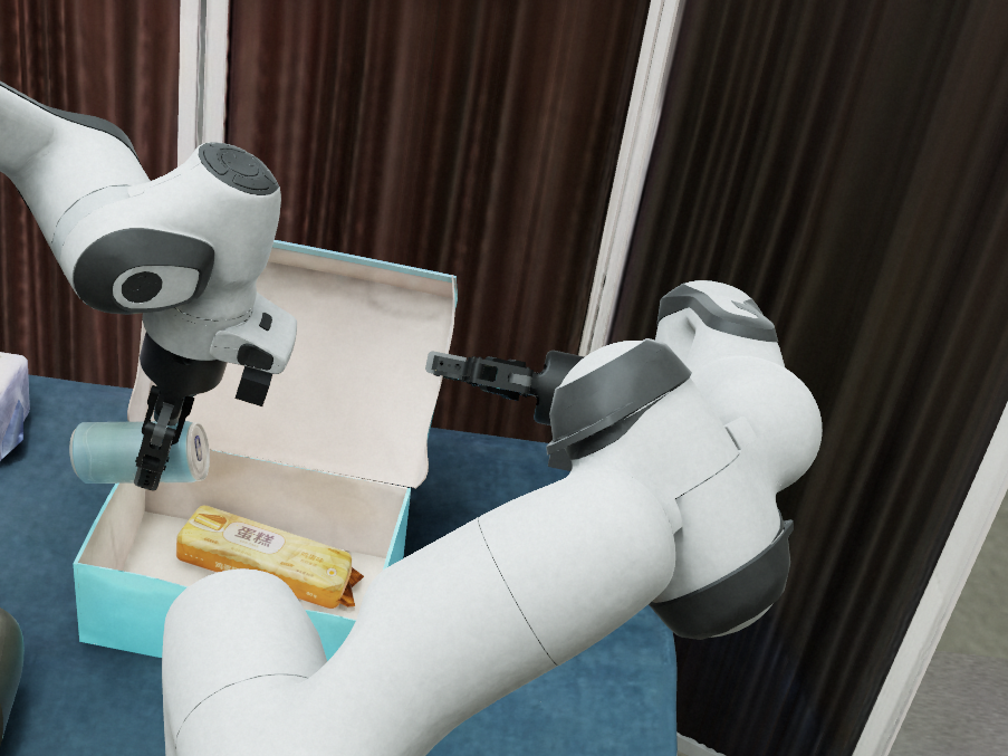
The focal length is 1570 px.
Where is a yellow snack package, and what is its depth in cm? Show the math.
Location: (327, 579)
Edges: (181, 529), (354, 585)
Size in pixels = √((354 − 181)² + (585 − 529)²) = 182 px
Actual size ≈ 18.6 cm
Distance = focal length × actual size / size in pixels = 1570 × 18.6 / 182 = 160.5 cm
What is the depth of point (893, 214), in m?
1.81
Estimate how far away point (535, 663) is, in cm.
99.3
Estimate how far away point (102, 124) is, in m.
1.29
